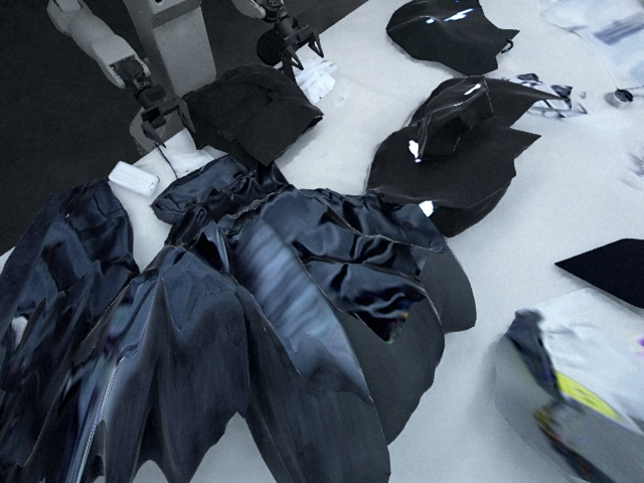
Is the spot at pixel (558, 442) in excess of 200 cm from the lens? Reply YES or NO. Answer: NO.
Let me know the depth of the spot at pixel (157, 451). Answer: 68.8 cm.
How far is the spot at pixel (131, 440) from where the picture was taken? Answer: 63.8 cm.
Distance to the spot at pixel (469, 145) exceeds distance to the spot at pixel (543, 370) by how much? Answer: 26.2 cm.
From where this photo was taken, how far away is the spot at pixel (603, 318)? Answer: 110.6 cm.
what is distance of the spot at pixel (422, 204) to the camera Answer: 110.4 cm.
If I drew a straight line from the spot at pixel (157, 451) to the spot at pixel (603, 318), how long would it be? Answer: 113.8 cm.
